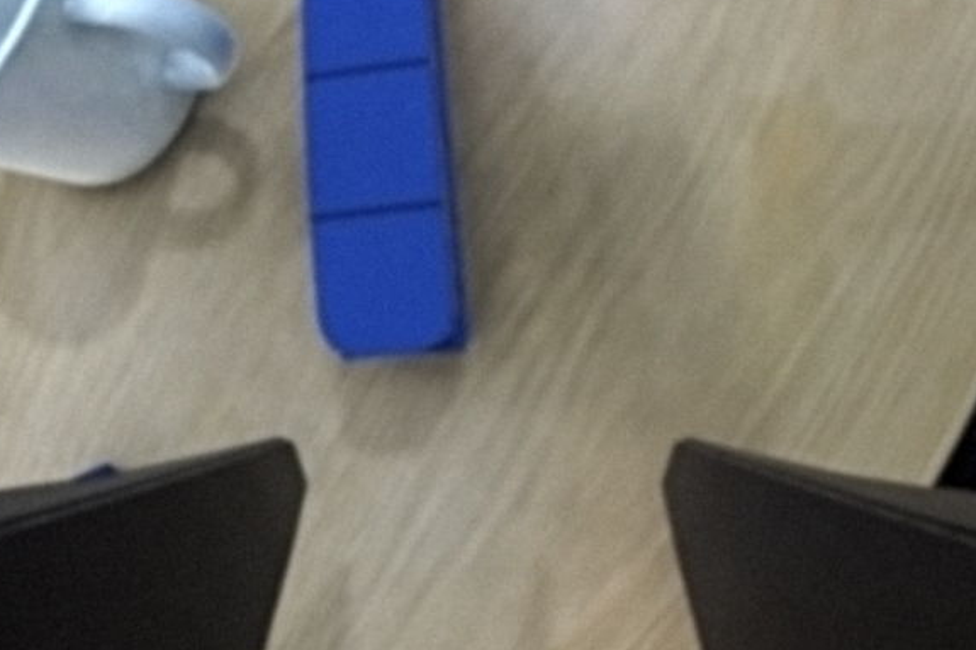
What is the projected distance from the fingertips to the white mug along the approach direction?
=> Approx. 0.057 m
How far in the gripper's pointing direction does the spot at pixel (22, 472) lie beyond the fingertips?
=> Approx. 0.051 m
how far r the fingers from the spot at pixel (919, 262)
=> Approx. 0.182 m
How far must the arm move sideways so the gripper is aligned with the white mug?
=> Left: 0.095 m
Which way is the spot at pixel (22, 472) from the fingertips, left or right, and how far?
=> Left: 0.178 m
How far must the fingertips go to be at the spot at pixel (718, 80)?
=> Approx. 0.153 m
